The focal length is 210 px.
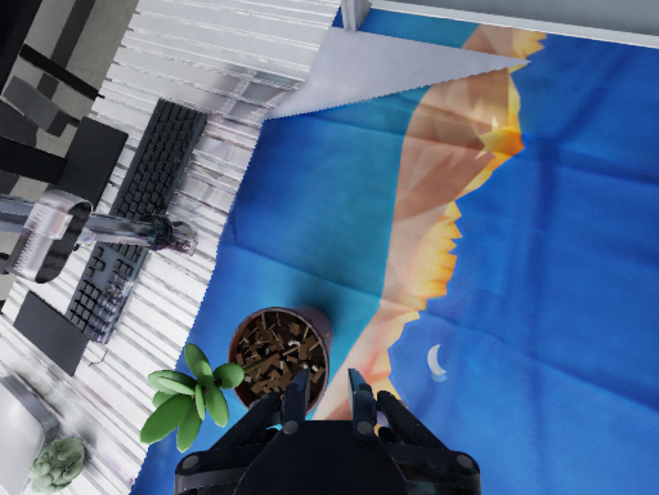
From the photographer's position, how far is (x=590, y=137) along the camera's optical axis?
261 mm

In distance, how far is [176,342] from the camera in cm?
35.9

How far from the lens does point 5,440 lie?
39.0 cm

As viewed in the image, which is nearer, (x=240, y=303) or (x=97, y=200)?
(x=240, y=303)

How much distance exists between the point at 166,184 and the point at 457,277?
0.492 m

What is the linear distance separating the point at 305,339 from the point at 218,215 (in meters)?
0.272

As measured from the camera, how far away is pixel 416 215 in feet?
0.968

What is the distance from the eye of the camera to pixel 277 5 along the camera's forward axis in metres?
0.382

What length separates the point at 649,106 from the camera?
25.1 centimetres

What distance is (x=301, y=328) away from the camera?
0.219m

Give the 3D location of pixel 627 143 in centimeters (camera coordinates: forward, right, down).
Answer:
(25.2, 35.7, -12.4)

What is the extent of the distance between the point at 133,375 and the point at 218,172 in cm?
38.9

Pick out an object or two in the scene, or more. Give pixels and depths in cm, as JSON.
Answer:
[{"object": "thin black slab", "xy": [39, 313], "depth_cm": 42.8}, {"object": "plant", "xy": [272, 339], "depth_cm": 22.2}, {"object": "monitor", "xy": [25, 160], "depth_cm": 39.8}, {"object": "black keyboard", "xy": [165, 172], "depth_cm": 37.8}]

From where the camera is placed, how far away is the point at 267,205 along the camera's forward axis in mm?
345

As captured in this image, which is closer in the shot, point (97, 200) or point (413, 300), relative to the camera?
point (413, 300)

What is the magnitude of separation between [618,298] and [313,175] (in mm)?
405

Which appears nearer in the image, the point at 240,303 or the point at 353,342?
the point at 353,342

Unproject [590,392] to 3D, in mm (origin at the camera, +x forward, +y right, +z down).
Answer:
(237, 293, 163)
